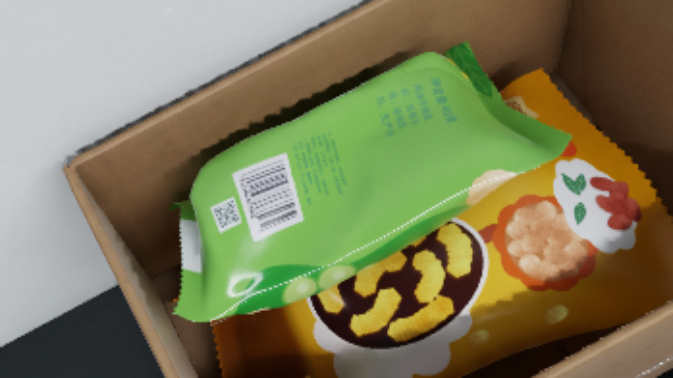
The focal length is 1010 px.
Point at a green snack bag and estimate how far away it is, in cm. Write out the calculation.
Location: (328, 188)
Opposite edges: (181, 266), (507, 104)
Span in the image = √((507 − 181)² + (266 − 104)²) = 364 px
Actual span ≈ 18.8 cm
Distance = focal length × actual span ÷ span in the image = 1010 × 18.8 ÷ 364 = 52.2 cm
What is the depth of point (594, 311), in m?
0.50
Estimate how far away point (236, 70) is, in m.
0.52
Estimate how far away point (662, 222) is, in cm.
51.4
